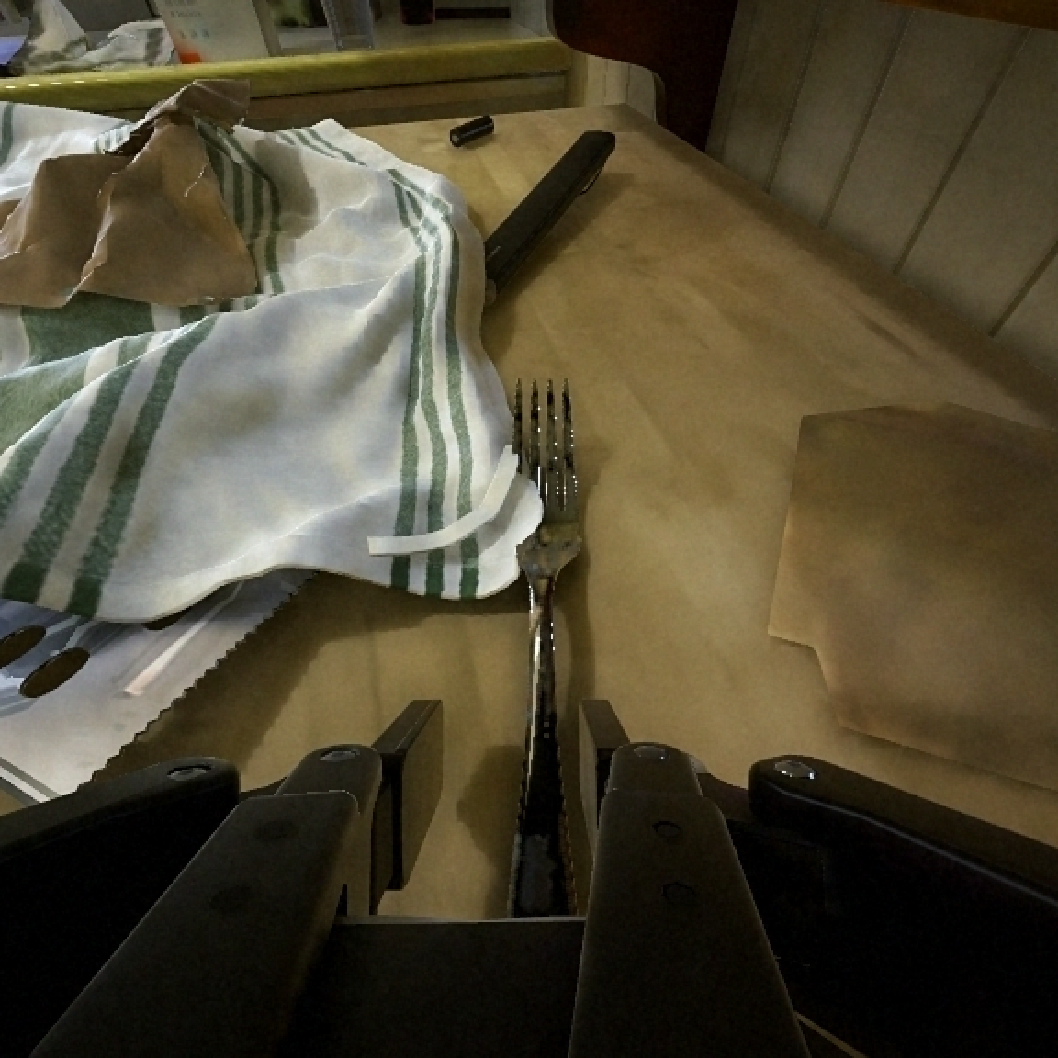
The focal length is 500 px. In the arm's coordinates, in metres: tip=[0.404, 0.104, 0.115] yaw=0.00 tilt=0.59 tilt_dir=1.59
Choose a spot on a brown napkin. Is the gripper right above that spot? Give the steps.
Brown napkin: at (1055, 614)
Going straight down, the gripper lands at: (514, 759)
Gap right in the picture ≈ 0.161 m
Gap up in the picture ≈ 0.039 m
Picture right, in the arm's axes = (cos(yaw), sin(yaw)) = (cos(0.00), sin(0.00)) = (1.000, 0.000)
Picture up, in the arm's axes = (-sin(yaw), cos(yaw)) = (0.000, 1.000)
Move = gap right × picture right + gap up × picture up = 0.161 × (1.000, 0.000) + 0.039 × (0.000, 1.000) = (0.161, 0.039) m
New position = tip + move = (0.404, 0.104) + (0.161, 0.039) = (0.565, 0.143) m
Length of the move = √(0.161² + 0.039²) = 0.166 m
Lined up (within 0.02 m)? 0.166 ≥ 0.02, so no
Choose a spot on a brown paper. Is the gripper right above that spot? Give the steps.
Brown paper: at (76, 230)
Going straight down, the gripper lands at: (514, 759)
Gap right in the picture ≈ -0.230 m
Gap up in the picture ≈ 0.248 m
Picture right, in the arm's axes = (cos(yaw), sin(yaw)) = (cos(0.00), sin(0.00)) = (1.000, 0.000)
Picture up, in the arm's axes = (-sin(yaw), cos(yaw)) = (0.000, 1.000)
Move = gap right × picture right + gap up × picture up = -0.230 × (1.000, 0.000) + 0.248 × (0.000, 1.000) = (-0.230, 0.248) m
New position = tip + move = (0.404, 0.104) + (-0.230, 0.248) = (0.174, 0.352) m
Length of the move = √((-0.230)² + 0.248²) = 0.338 m
Lined up (within 0.02 m)? 0.338 ≥ 0.02, so no
